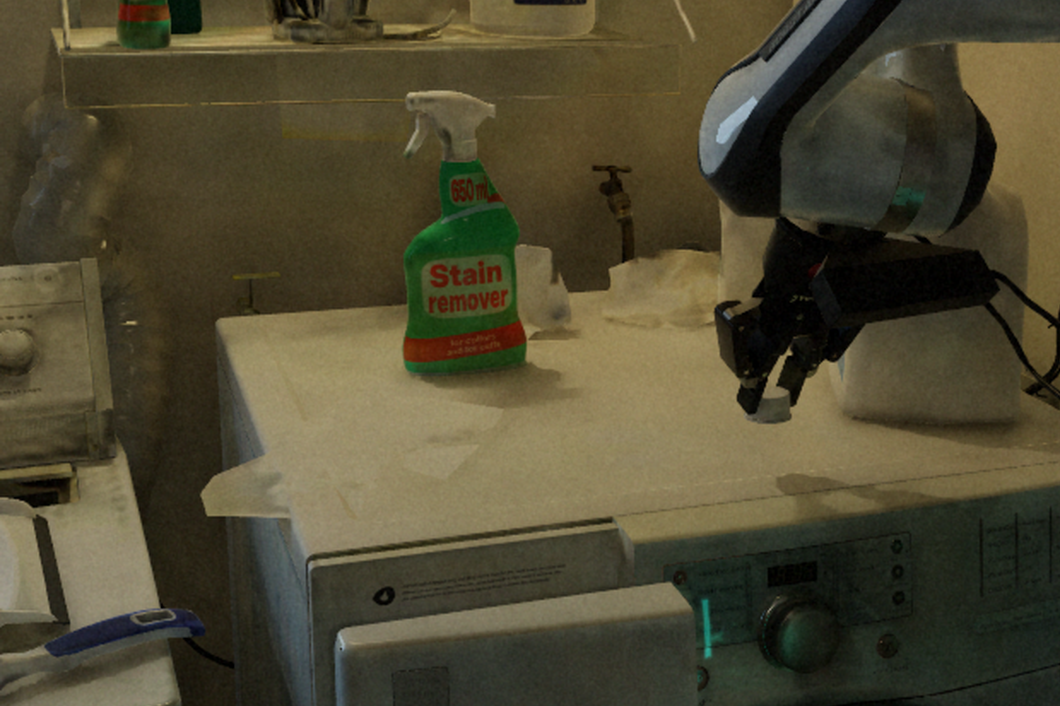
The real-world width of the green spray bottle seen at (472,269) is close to 0.3 ft.
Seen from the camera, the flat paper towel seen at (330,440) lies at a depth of 4.2 ft.
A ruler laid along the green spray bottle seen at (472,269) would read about 0.7 ft.
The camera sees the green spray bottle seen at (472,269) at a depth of 4.8 ft.
